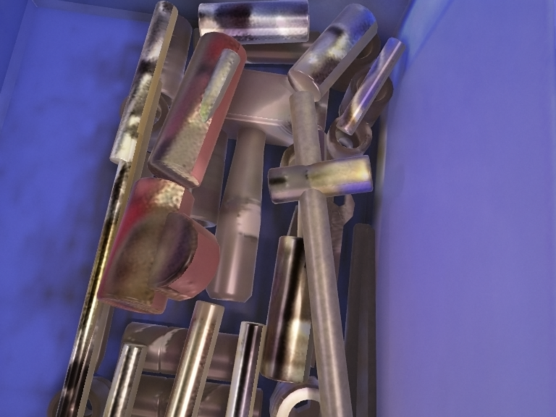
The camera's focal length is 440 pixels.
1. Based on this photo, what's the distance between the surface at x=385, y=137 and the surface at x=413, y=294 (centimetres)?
10.6 cm
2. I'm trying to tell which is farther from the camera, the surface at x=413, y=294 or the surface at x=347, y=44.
The surface at x=347, y=44
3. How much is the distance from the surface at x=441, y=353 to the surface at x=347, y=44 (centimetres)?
15.4 cm
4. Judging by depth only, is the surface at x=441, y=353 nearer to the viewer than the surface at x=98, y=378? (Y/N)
Y
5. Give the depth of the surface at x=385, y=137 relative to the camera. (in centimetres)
25.0 cm
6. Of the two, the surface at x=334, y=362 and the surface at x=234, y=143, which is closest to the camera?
The surface at x=334, y=362
